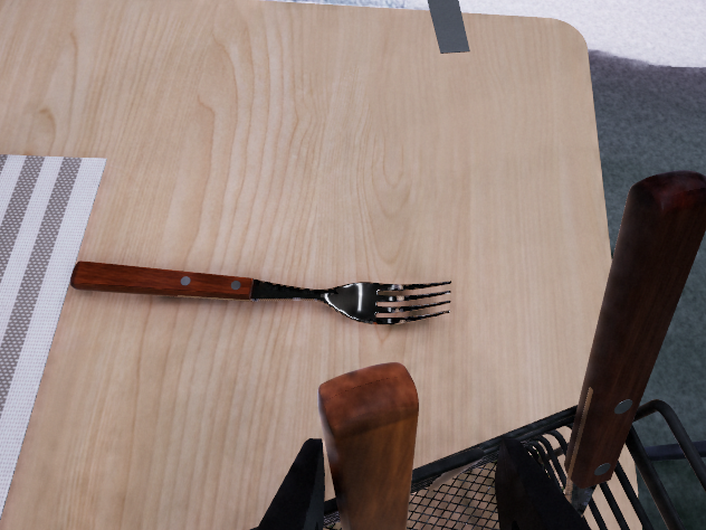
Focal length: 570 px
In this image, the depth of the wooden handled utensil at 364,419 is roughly 85 millimetres.
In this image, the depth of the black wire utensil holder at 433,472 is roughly 132 millimetres.
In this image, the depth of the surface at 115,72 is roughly 383 millimetres.
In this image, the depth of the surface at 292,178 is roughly 346 millimetres.
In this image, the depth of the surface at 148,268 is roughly 311 millimetres.
